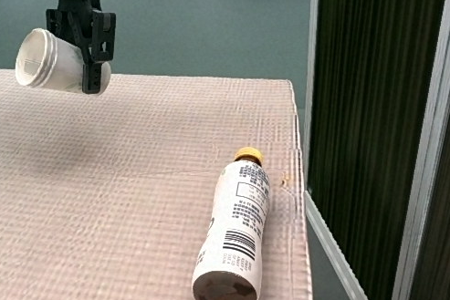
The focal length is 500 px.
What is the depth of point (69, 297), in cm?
49.1
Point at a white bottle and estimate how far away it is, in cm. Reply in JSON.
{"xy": [214, 278], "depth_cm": 43.7}
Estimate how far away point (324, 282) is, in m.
1.32
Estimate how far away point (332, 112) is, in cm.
127.6
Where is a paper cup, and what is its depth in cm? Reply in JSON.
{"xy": [40, 41], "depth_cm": 63.6}
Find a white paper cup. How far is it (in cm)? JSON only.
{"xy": [74, 83], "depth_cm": 62.5}
